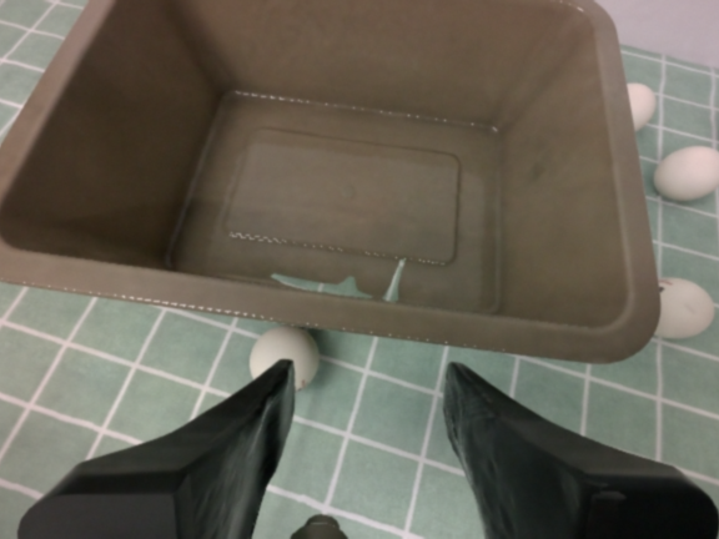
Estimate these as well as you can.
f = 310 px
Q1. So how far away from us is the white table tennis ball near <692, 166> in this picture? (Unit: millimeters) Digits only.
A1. 220

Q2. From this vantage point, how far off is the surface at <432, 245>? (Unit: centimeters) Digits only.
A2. 23.3

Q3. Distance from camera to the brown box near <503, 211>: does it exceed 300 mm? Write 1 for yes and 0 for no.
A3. 0

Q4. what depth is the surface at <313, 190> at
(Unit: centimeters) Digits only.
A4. 24.6

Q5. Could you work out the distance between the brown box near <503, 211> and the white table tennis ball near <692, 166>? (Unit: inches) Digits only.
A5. 5.3

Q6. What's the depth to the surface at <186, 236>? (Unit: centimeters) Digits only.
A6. 23.5

